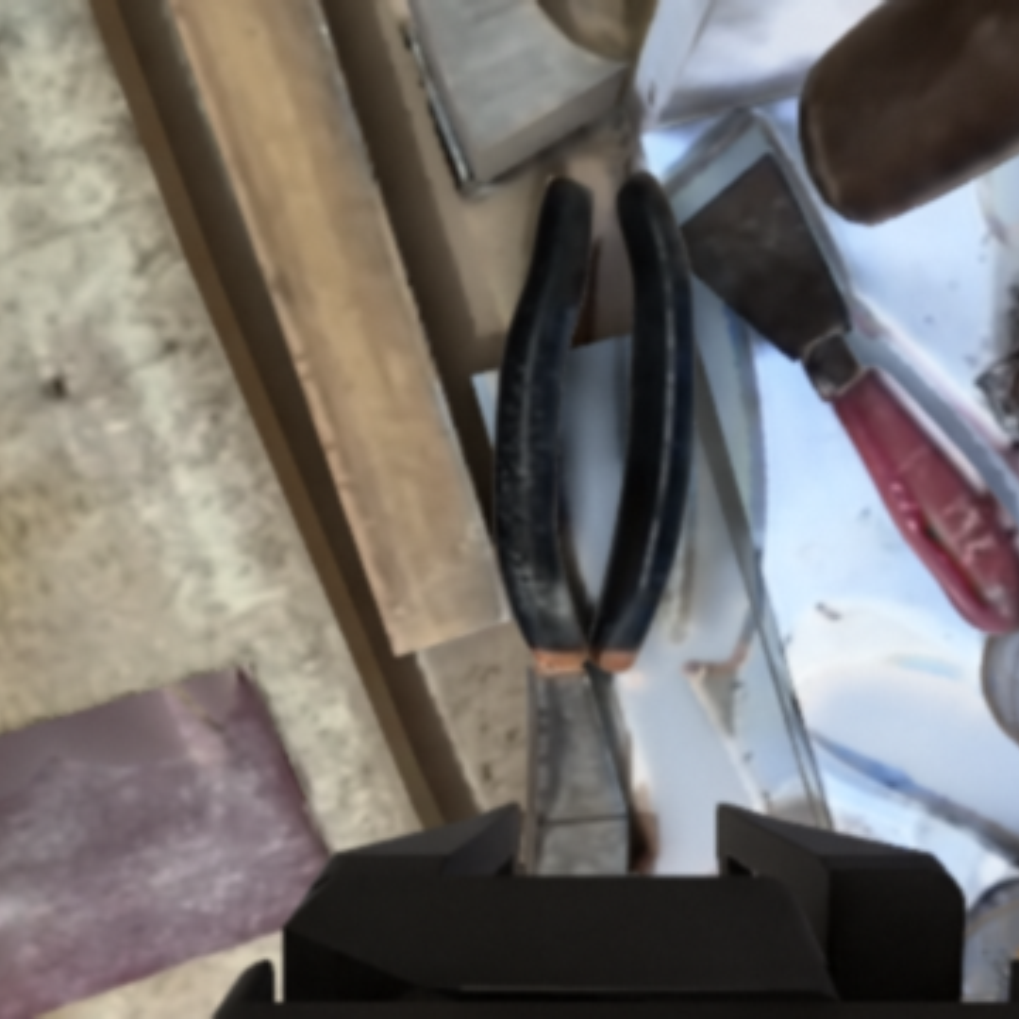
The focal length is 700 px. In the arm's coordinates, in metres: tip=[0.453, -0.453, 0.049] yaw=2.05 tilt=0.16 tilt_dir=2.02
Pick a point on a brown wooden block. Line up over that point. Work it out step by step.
Brown wooden block: pixel (281, 60)
Going straight down, the gripper lands at: (589, 748)
Error right in the picture ≈ -0.087 m
Error up in the picture ≈ 0.205 m
Picture right, in the arm's axes = (cos(yaw), sin(yaw)) = (cos(2.05), sin(2.05)) = (-0.461, 0.887)
Picture up, in the arm's axes = (-sin(yaw), cos(yaw)) = (-0.887, -0.461)
Move = error right * picture right + error up * picture up = -0.087 * (-0.461, 0.887) + 0.205 * (-0.887, -0.461) = (-0.142, -0.172) m
Target = tip + move = (0.453, -0.453) + (-0.142, -0.172) = (0.311, -0.625) m
Length of the move = sqrt((-0.142)^2 + (-0.172)^2) = 0.223 m
Lined up already (within 0.02 m)? 0.223 >= 0.02, so no
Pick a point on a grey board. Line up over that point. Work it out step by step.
Grey board: pixel (527, 106)
Going straight down, the gripper lands at: (589, 748)
Error right in the picture ≈ -0.017 m
Error up in the picture ≈ 0.202 m
Picture right, in the arm's axes = (cos(yaw), sin(yaw)) = (cos(2.05), sin(2.05)) = (-0.461, 0.887)
Picture up, in the arm's axes = (-sin(yaw), cos(yaw)) = (-0.887, -0.461)
Move = error right * picture right + error up * picture up = -0.017 * (-0.461, 0.887) + 0.202 * (-0.887, -0.461) = (-0.171, -0.108) m
Target = tip + move = (0.453, -0.453) + (-0.171, -0.108) = (0.282, -0.561) m
Length of the move = sqrt((-0.171)^2 + (-0.108)^2) = 0.202 m
Lined up already (within 0.02 m)? 0.202 >= 0.02, so no
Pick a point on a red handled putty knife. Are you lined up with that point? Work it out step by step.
Red handled putty knife: pixel (799, 301)
Going straight down, the gripper lands at: (589, 748)
Error right in the picture ≈ 0.072 m
Error up in the picture ≈ 0.144 m
Picture right, in the arm's axes = (cos(yaw), sin(yaw)) = (cos(2.05), sin(2.05)) = (-0.461, 0.887)
Picture up, in the arm's axes = (-sin(yaw), cos(yaw)) = (-0.887, -0.461)
Move = error right * picture right + error up * picture up = 0.072 * (-0.461, 0.887) + 0.144 * (-0.887, -0.461) = (-0.161, -0.003) m
Target = tip + move = (0.453, -0.453) + (-0.161, -0.003) = (0.292, -0.456) m
Length of the move = sqrt((-0.161)^2 + (-0.003)^2) = 0.161 m
Lined up (within 0.02 m)? 0.161 >= 0.02, so no
